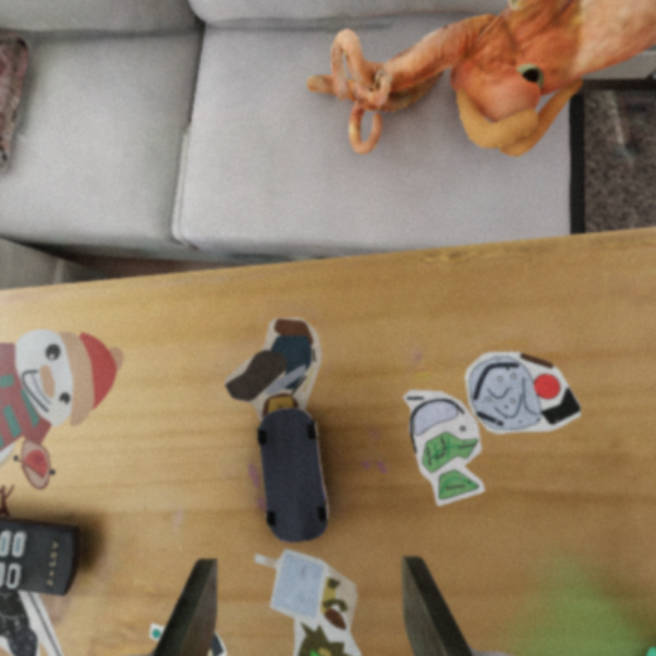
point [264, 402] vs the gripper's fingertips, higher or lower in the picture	higher
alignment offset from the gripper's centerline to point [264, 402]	left by 1.0 inches, up by 1.5 inches
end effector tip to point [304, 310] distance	5.0 inches
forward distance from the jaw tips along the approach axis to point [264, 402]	3.3 inches
